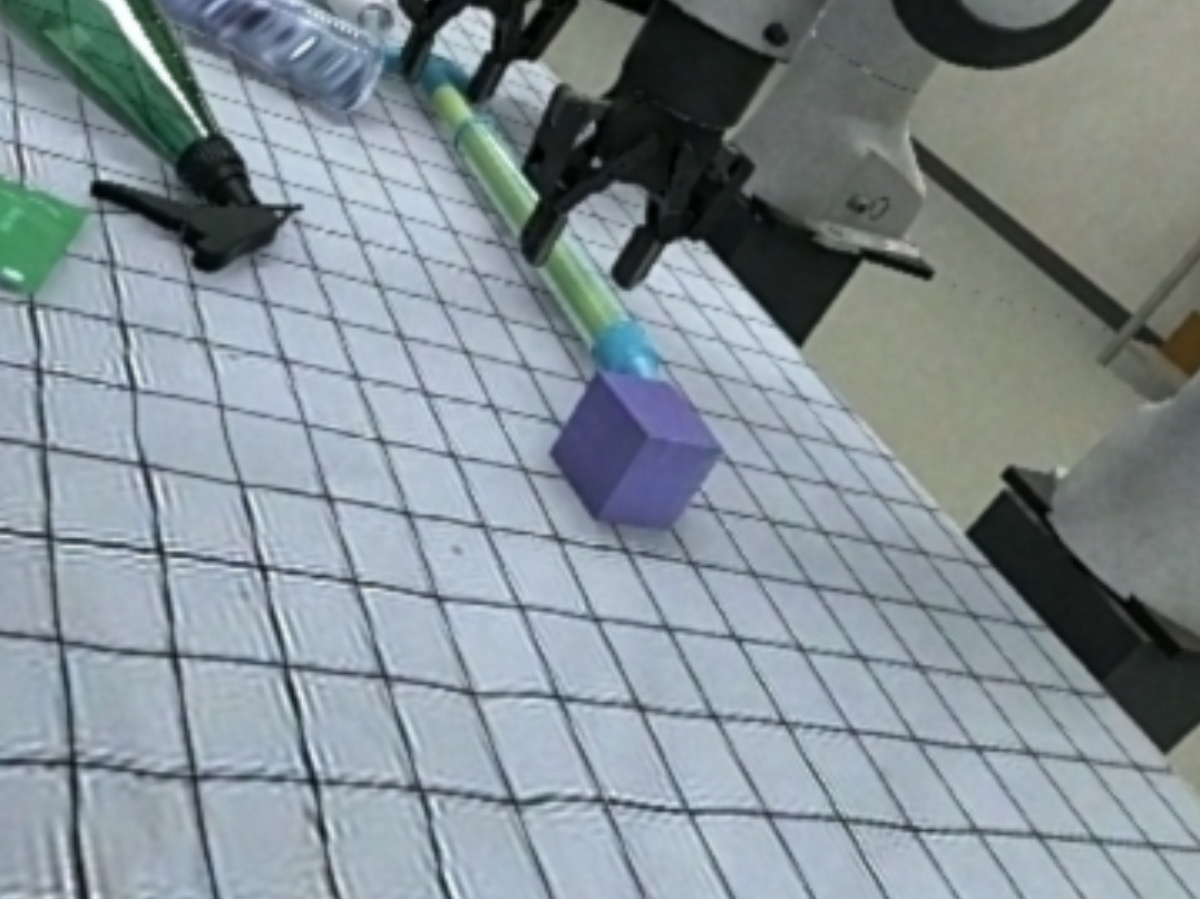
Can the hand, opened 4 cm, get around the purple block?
Nope

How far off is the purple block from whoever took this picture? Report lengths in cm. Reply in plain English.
About 60.0 cm from the camera.

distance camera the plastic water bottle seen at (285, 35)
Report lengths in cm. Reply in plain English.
The camera is 87.2 cm from the plastic water bottle seen at (285, 35).

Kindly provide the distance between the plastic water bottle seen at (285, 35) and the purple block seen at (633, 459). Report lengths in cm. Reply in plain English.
roughly 43.1 cm

